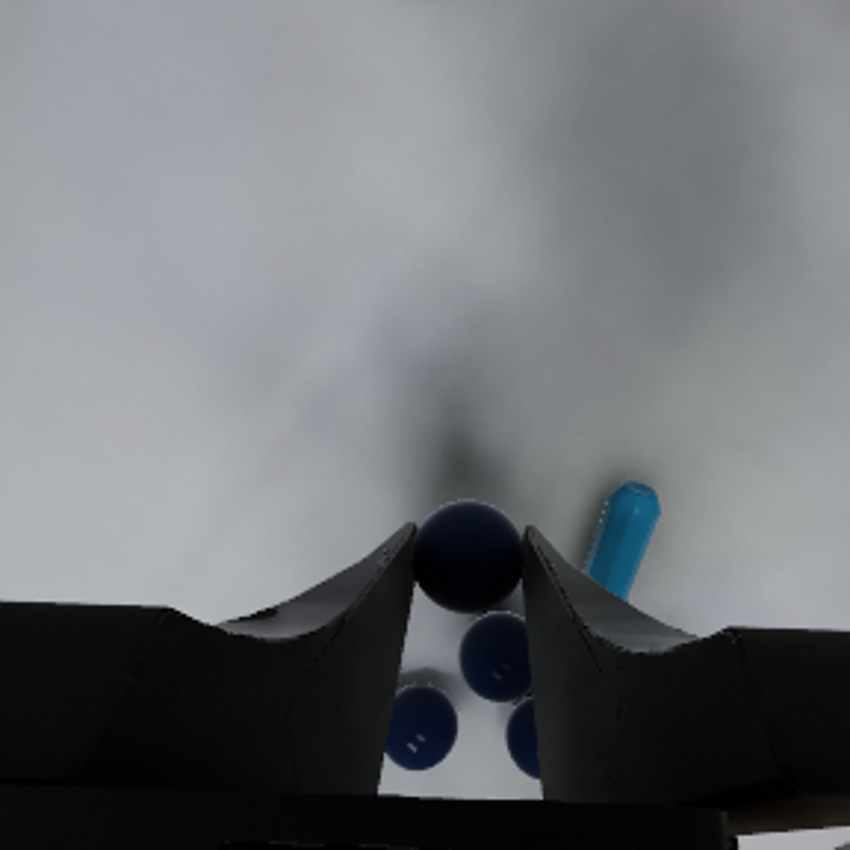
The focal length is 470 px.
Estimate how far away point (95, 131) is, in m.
0.12
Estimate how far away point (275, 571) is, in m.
0.19
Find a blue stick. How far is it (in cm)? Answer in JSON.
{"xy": [633, 506], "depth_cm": 15.8}
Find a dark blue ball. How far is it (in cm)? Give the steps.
Position in the image: (455, 535)
Endpoints: (469, 498), (469, 613)
Size in pixels = 613 - 498 = 115 px
True size: about 3.2 cm
Distance from the camera = focal length * true size / size in pixels = 470 * 3.2 / 115 = 13.1 cm
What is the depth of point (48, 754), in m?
0.03
